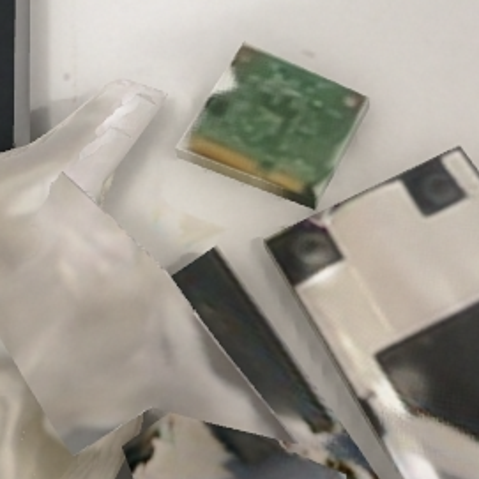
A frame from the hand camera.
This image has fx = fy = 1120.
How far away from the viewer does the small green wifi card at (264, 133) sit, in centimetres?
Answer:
~21 cm
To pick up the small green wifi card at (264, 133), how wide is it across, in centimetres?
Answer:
~3 cm
